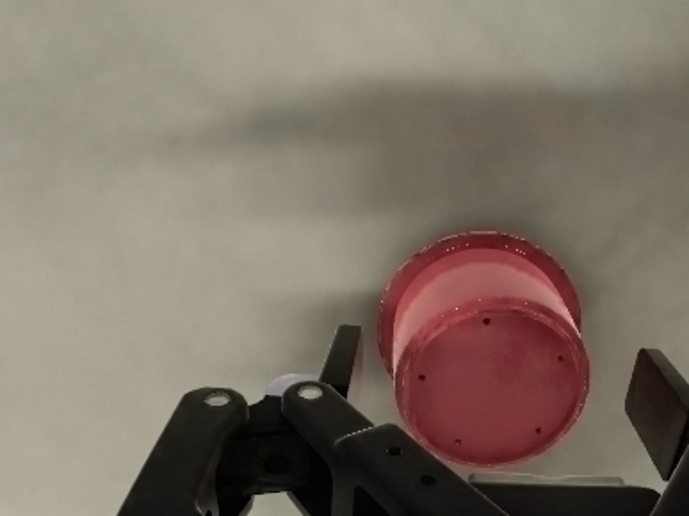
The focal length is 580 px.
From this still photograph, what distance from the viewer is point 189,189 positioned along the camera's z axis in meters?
0.21

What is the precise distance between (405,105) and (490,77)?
0.03 metres

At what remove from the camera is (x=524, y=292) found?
0.15 meters

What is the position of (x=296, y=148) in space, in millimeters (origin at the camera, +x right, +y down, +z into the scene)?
(-17, -38, 197)

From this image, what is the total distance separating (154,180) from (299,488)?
134mm

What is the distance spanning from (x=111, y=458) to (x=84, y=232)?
0.11 meters

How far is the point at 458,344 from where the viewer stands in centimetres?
14.9

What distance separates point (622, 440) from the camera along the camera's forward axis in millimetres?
217

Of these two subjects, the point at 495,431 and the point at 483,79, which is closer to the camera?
the point at 495,431

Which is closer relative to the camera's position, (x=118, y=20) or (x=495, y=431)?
(x=495, y=431)

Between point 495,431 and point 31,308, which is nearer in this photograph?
point 495,431

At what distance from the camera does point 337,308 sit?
0.700 ft

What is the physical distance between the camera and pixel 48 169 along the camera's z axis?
20.9 cm

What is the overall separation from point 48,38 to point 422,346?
0.18 meters

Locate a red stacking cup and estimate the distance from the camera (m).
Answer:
(490, 374), 0.151 m

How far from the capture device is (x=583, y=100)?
0.18 metres

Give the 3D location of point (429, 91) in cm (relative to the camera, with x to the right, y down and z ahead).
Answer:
(2.7, -5.6, 18.6)

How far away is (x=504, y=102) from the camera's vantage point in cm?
18.4
